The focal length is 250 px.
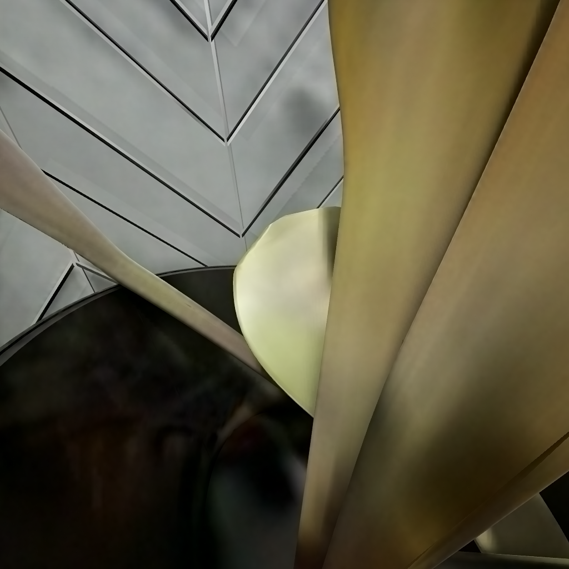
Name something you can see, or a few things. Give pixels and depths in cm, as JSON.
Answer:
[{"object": "wooden spoon", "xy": [64, 223], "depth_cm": 8.1}]

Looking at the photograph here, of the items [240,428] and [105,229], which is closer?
[240,428]

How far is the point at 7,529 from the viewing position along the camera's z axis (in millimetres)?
42

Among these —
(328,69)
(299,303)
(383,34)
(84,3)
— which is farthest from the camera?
(328,69)

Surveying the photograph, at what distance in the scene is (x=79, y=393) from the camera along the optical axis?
0.072 meters

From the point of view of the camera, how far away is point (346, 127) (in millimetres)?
47

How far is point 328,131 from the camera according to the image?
234mm

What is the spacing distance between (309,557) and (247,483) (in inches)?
4.36

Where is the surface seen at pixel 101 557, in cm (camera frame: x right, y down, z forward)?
(-4.4, 6.6, 6.1)

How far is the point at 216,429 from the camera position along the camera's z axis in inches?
6.56

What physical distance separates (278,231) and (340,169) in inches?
7.91

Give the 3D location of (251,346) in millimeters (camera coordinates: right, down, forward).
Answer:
(-9, 18, 72)

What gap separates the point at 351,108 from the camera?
4.6 cm

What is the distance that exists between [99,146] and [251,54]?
137 mm

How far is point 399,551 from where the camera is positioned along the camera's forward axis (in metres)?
0.035

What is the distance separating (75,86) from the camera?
175 mm

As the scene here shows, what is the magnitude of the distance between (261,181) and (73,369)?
0.208m

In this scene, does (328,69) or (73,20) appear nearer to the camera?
(73,20)
